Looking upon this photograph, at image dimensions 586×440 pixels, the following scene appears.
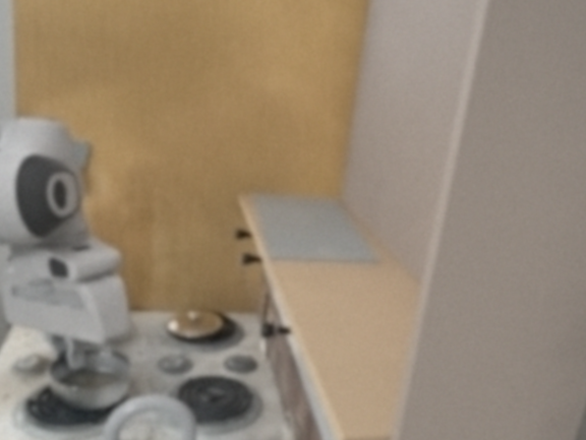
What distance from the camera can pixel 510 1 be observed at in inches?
12.71

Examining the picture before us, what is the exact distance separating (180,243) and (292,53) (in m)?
0.347

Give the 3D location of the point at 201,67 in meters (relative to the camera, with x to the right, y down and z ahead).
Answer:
(-0.132, -0.223, 0.927)

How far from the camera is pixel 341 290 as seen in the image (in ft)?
2.124

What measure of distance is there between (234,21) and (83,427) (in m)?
0.586

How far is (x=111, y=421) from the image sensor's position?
1.802ft

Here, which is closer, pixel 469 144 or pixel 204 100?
pixel 469 144

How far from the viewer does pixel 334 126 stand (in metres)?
0.988

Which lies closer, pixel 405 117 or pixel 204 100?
pixel 405 117

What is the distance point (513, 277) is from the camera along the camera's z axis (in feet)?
1.235

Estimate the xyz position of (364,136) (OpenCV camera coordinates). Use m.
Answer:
(0.110, -0.126, 0.927)

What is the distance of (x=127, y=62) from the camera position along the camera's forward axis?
2.978 ft

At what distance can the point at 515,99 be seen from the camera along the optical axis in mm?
340

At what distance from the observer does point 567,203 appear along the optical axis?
1.206ft

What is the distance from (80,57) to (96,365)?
427 mm

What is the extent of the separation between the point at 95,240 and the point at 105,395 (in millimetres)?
181
